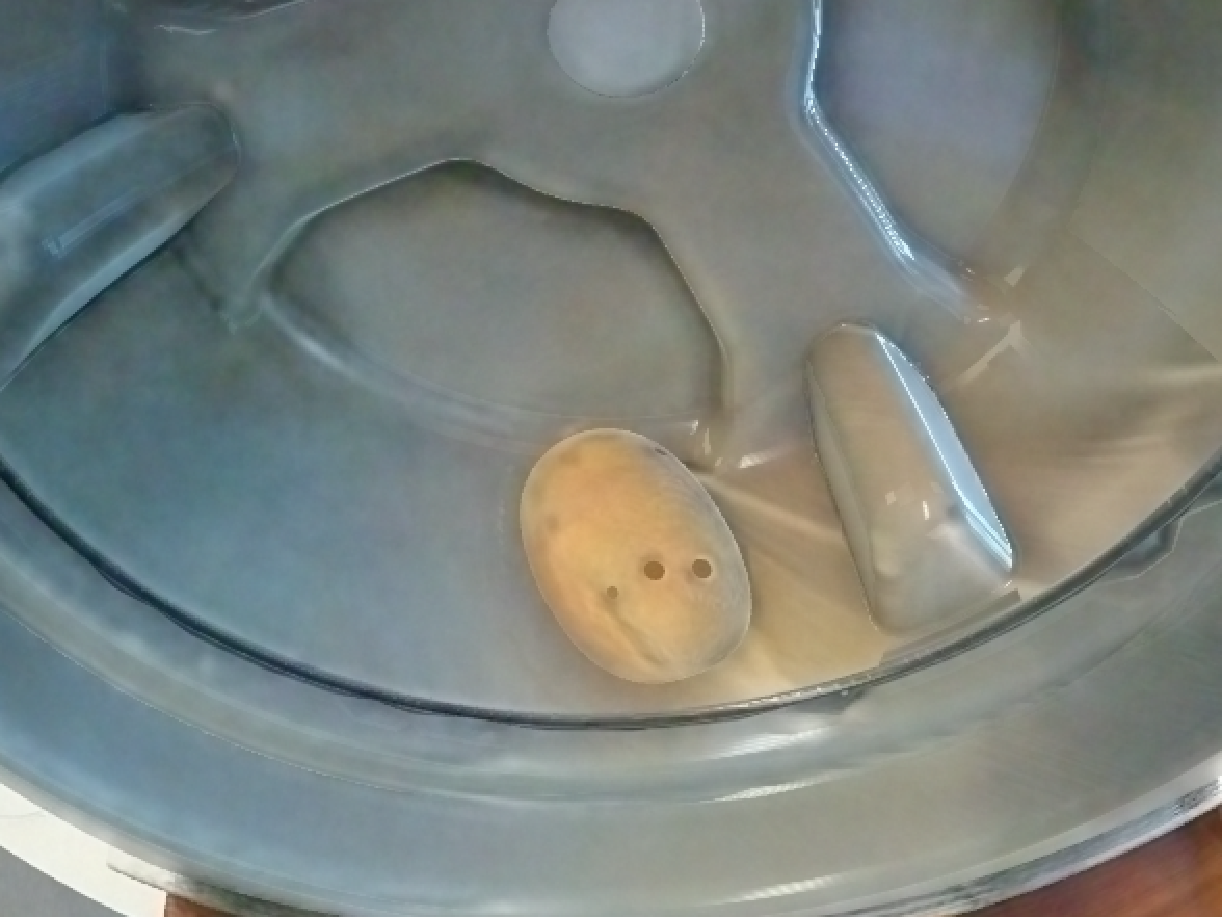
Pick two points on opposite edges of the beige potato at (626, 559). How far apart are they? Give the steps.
Real size ≈ 3.8 cm
Endpoints: (550, 608), (715, 505)
Size in pixels = sqrt((715 - 550)^2 + (608 - 505)^2) = 195 px
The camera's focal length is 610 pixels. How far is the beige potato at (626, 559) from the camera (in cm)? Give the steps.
Distance = focal length * real size / size in pixels = 610 * 3.8 / 195 = 11.9 cm
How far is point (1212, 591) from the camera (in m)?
0.085
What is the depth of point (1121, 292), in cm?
10.6
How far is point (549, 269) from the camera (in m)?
0.139
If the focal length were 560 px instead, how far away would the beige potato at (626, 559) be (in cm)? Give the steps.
Distance = focal length * real size / size in pixels = 560 * 3.8 / 195 = 10.9 cm
